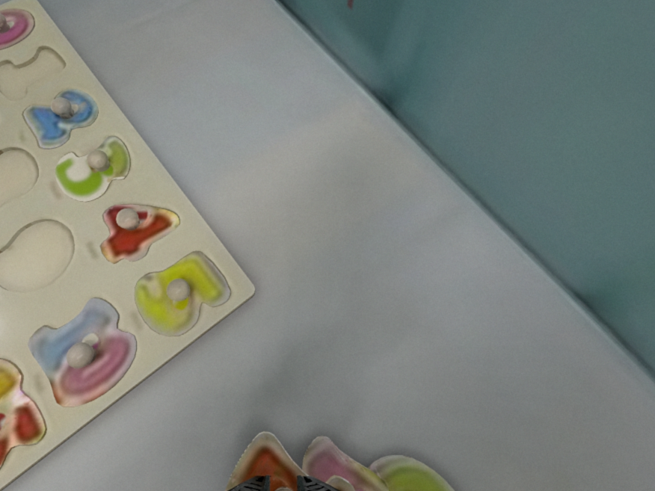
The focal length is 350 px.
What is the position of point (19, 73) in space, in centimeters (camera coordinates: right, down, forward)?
(-21.5, -11.9, 20.4)

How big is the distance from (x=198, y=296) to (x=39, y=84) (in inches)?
7.30

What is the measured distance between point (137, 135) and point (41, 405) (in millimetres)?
155

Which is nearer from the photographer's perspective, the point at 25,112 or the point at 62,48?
the point at 25,112

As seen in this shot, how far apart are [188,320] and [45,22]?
0.25 meters

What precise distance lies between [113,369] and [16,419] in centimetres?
4.6

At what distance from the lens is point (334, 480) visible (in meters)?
0.14

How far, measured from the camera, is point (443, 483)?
17.2 centimetres

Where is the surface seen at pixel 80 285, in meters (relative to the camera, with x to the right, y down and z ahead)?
(-0.133, 0.021, 0.167)

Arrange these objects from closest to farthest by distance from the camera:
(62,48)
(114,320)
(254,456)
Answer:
(254,456) → (114,320) → (62,48)

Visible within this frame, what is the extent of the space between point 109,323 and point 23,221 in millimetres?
82

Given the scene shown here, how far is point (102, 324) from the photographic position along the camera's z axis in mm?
162

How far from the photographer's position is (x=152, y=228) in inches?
7.19

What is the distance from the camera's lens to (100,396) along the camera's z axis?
153 millimetres

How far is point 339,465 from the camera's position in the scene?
16.4 cm

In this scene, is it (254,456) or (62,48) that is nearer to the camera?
(254,456)

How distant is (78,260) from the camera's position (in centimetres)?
17.0

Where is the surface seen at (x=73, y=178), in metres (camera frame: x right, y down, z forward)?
(-0.153, -0.040, 0.183)

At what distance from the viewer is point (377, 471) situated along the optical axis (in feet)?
0.55

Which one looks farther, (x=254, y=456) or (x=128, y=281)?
(x=128, y=281)

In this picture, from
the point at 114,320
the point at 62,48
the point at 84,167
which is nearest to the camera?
the point at 114,320

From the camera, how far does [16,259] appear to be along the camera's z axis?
167mm

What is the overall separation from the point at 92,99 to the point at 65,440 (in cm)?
19.8
